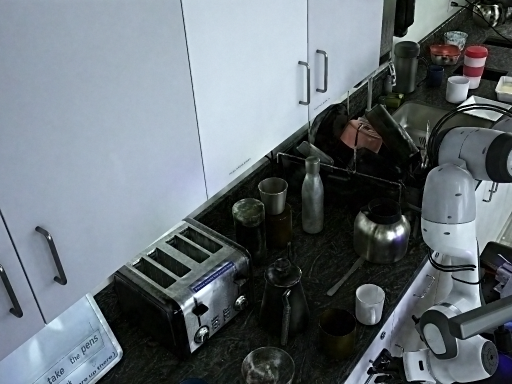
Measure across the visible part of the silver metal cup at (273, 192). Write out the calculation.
Real size ≈ 11.3 cm
Edges: (273, 177), (273, 214)
Apparent size = 214 - 177 = 37 px
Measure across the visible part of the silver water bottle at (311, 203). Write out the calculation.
Real size ≈ 6.6 cm
Edges: (302, 203), (323, 203)
Apparent size = 323 - 302 = 21 px
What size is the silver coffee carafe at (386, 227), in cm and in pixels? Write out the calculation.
Real size ≈ 19.1 cm
Edges: (379, 263), (392, 200)
Apparent size = sqrt((392 - 379)^2 + (263 - 200)^2) = 64 px
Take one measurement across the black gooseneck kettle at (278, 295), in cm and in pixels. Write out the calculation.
Real size ≈ 10.8 cm
Edges: (262, 299), (303, 290)
Apparent size = sqrt((303 - 262)^2 + (299 - 290)^2) = 42 px
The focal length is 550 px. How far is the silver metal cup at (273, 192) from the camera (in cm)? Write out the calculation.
Depth = focal length * real size / apparent size = 550 * 11.3 / 37 = 168.0 cm
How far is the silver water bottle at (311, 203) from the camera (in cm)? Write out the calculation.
Depth = focal length * real size / apparent size = 550 * 6.6 / 21 = 172.9 cm
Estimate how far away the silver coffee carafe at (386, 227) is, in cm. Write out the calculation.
Depth = focal length * real size / apparent size = 550 * 19.1 / 64 = 164.1 cm
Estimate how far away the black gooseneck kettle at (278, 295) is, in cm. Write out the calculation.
Depth = focal length * real size / apparent size = 550 * 10.8 / 42 = 141.4 cm
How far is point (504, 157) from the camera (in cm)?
108.8
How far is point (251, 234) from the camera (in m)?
1.576
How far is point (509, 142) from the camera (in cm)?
109.1
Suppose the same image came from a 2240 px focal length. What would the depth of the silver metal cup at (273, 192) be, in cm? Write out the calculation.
Depth = focal length * real size / apparent size = 2240 * 11.3 / 37 = 684.1 cm
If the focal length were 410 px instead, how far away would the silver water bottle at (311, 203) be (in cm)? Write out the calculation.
Depth = focal length * real size / apparent size = 410 * 6.6 / 21 = 128.9 cm
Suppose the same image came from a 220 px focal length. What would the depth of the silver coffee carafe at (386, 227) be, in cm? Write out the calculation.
Depth = focal length * real size / apparent size = 220 * 19.1 / 64 = 65.7 cm
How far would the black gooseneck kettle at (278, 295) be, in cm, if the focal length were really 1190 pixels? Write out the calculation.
Depth = focal length * real size / apparent size = 1190 * 10.8 / 42 = 306.0 cm
